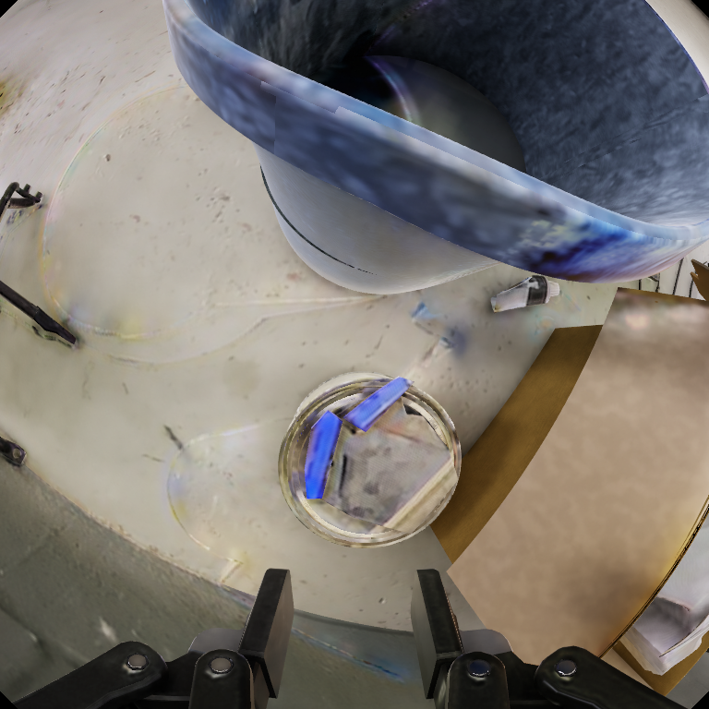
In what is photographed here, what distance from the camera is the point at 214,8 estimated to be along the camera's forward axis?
8.1 centimetres

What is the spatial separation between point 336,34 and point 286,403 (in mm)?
354

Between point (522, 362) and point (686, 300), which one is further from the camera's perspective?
point (522, 362)

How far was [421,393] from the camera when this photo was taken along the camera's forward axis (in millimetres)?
269

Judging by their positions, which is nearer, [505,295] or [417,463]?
[417,463]

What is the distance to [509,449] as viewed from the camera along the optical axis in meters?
0.297

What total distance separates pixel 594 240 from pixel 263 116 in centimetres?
8.1

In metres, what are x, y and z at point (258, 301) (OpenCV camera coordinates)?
(-0.100, -0.055, 0.339)

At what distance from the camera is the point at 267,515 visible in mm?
345

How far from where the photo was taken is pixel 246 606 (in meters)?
0.321

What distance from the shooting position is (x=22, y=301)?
0.253m

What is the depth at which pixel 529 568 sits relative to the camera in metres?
0.161

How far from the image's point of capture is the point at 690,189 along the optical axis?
0.086 metres

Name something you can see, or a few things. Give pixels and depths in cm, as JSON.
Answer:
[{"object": "small white container", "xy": [522, 292], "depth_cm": 33.8}, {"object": "round tin", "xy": [340, 387], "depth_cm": 26.3}, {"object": "blue strip", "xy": [315, 478], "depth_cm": 25.0}]

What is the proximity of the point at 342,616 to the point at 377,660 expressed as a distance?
0.081 metres

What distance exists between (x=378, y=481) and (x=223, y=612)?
26.5 centimetres

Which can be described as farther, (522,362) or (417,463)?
(522,362)

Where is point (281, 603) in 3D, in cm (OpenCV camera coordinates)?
(-2.0, 6.7, 7.3)
